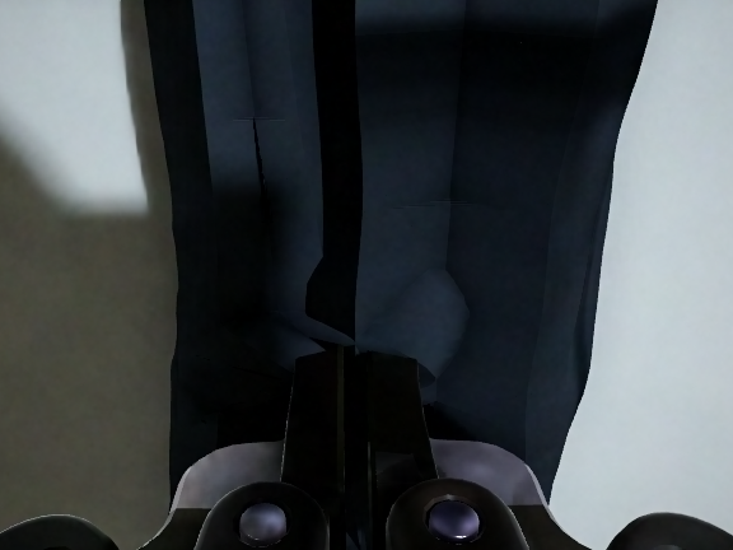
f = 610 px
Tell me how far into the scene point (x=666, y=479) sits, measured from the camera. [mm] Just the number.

169

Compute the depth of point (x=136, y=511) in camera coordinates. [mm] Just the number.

169

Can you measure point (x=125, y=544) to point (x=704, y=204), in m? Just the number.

0.174

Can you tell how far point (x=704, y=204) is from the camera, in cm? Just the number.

13.2

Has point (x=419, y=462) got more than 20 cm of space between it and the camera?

no

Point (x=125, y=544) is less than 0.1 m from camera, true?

no

